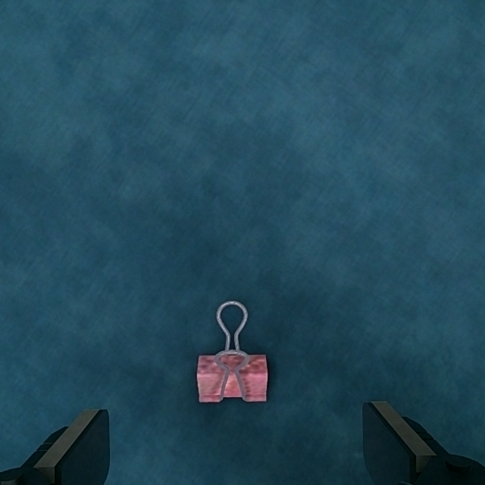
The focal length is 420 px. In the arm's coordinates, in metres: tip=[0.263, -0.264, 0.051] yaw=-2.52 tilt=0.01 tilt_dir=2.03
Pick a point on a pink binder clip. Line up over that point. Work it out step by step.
Pink binder clip: pixel (223, 371)
Going straight down, the gripper lands at: (236, 380)
Gap right in the image ≈ -0.005 m
Gap up in the image ≈ 0.005 m
Image right, in the arm's axes = (cos(yaw), sin(yaw)) = (cos(-2.52), sin(-2.52)) = (-0.813, -0.582)
Image up, in the arm's axes = (-sin(yaw), cos(yaw)) = (0.582, -0.813)
Move = gap right · image right + gap up · image up = -0.005 · (-0.813, -0.582) + 0.005 · (0.582, -0.813) = (0.007, -0.001) m
Target = tip + move = (0.263, -0.264) + (0.007, -0.001) = (0.270, -0.265) m
Length of the move = √(0.007² + (-0.001)²) = 0.007 m
Lined up before moving (within 0.02 m)? 0.007 < 0.02, so yes
